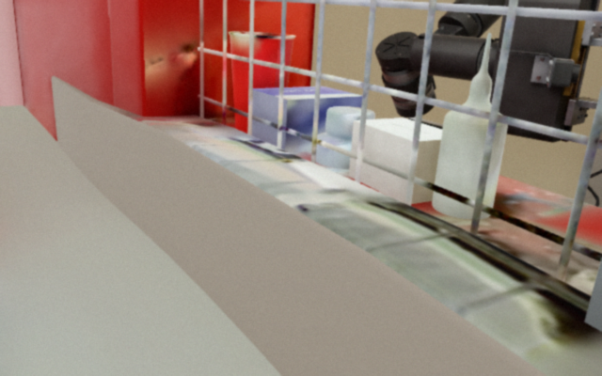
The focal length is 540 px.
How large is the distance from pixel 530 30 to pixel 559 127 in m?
0.102

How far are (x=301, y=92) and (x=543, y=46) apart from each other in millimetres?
254

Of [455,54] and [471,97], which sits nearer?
[471,97]

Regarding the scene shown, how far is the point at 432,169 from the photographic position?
34.1 centimetres

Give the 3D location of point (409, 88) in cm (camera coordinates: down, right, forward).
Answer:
(-12.6, 13.8, 68.4)

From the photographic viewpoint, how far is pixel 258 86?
48.8cm

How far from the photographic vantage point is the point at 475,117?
305 mm

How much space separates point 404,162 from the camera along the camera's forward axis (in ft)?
1.099

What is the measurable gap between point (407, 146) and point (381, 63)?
1.220 feet

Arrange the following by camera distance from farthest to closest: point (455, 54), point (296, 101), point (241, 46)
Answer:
point (455, 54)
point (241, 46)
point (296, 101)

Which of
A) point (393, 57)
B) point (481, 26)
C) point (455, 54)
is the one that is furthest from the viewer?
point (481, 26)

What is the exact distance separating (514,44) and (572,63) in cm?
7.5

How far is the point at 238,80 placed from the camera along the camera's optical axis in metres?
0.493

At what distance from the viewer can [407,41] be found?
2.195ft

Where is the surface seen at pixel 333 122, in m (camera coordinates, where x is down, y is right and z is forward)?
(-0.050, 0.025, 0.412)

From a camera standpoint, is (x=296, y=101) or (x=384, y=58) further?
(x=384, y=58)

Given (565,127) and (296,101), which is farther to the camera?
(565,127)

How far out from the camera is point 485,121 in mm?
303

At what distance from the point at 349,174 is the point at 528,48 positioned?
27.8 centimetres

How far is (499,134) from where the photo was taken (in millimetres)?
307

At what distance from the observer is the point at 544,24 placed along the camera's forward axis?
1.729 feet

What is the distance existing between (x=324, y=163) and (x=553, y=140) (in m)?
0.274

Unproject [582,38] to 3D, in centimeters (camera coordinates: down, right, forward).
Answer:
(-14.2, 26.6, 50.8)
